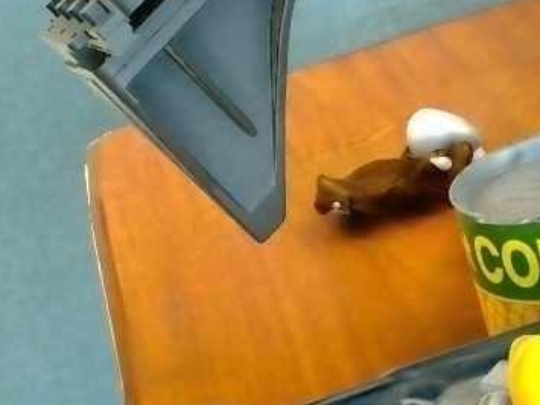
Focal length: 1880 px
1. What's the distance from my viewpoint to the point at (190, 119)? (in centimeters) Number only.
60.0
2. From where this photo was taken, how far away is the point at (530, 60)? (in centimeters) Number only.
84.9
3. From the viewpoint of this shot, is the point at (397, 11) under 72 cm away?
No
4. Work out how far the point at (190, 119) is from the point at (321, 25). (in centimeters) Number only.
43.6
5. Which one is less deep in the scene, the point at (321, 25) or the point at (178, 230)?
point at (178, 230)
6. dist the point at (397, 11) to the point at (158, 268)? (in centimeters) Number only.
32.8
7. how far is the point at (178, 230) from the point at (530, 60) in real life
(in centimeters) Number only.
18.6
